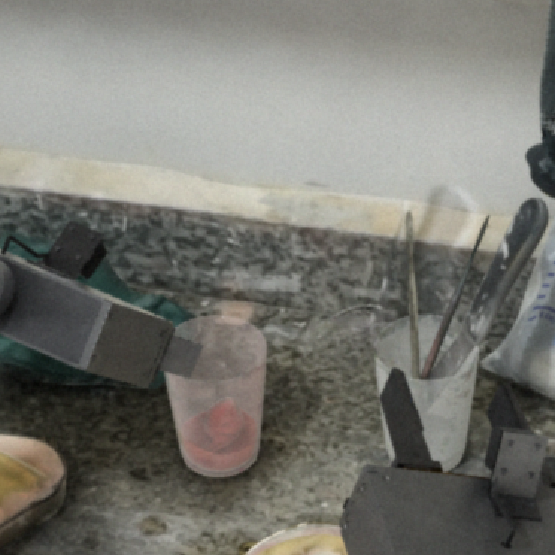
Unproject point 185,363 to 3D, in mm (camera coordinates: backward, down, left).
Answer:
(-1806, 55, 59)

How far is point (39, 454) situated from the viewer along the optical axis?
1887 millimetres

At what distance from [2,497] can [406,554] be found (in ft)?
1.571

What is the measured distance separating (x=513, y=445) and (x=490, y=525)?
1.87 inches

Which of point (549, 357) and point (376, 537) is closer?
point (376, 537)

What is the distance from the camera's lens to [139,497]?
188.2 cm

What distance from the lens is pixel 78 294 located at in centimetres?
165.1

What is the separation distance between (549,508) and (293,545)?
12.52 inches

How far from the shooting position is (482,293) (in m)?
1.837

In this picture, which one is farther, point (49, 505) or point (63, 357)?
point (49, 505)

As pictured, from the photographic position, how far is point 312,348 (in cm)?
199.8

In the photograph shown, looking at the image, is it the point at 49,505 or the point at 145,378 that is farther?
the point at 49,505

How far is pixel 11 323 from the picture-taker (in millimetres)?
1666

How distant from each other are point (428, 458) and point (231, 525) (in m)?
0.352

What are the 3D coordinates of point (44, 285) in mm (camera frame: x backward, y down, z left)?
(-1661, 5, 138)

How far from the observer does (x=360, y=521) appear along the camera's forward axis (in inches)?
58.43

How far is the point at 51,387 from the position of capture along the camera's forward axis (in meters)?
1.973
